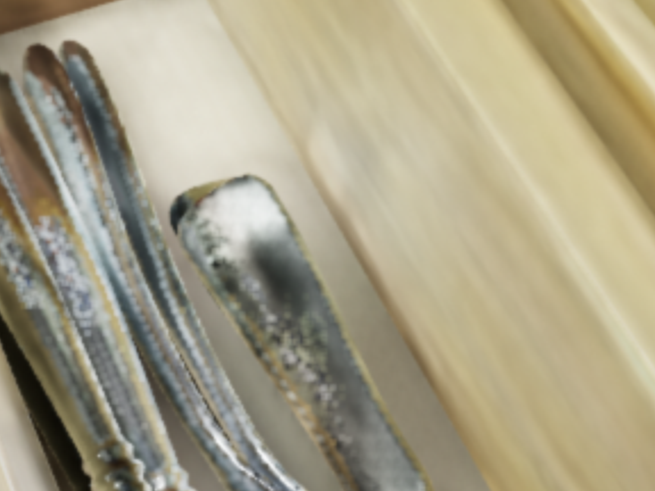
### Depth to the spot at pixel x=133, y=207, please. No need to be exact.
20 cm

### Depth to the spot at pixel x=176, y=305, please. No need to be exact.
19 cm

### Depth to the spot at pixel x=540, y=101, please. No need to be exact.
16 cm

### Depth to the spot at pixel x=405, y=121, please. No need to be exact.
18 cm

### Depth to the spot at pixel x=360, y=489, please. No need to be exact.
18 cm

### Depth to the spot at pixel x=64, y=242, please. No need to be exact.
19 cm

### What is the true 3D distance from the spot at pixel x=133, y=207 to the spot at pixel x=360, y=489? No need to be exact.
6 cm

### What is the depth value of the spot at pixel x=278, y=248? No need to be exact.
20 cm

